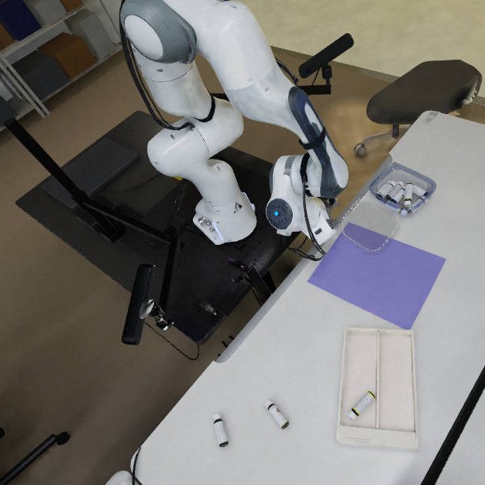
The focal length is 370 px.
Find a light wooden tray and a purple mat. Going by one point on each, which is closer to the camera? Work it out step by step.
Light wooden tray: pixel (391, 378), depth: about 93.9 cm
Purple mat: pixel (386, 289), depth: about 107.4 cm
Compare the depths: 93.9 < 107.4
Closer to the camera: light wooden tray
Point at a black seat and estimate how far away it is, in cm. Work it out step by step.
Location: (453, 81)
Opposite edges: (368, 118), (481, 73)
Size in pixels = sqrt((481 - 368)^2 + (118 - 73)^2) = 122 px
Physical size: about 65.6 cm
Distance from the camera = focal length * physical size / size in pixels = 370 * 65.6 / 122 = 199.0 cm
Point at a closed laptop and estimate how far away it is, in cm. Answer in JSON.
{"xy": [115, 155], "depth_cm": 158.3}
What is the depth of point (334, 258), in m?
1.162
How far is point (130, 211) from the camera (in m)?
1.380
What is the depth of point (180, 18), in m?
0.572
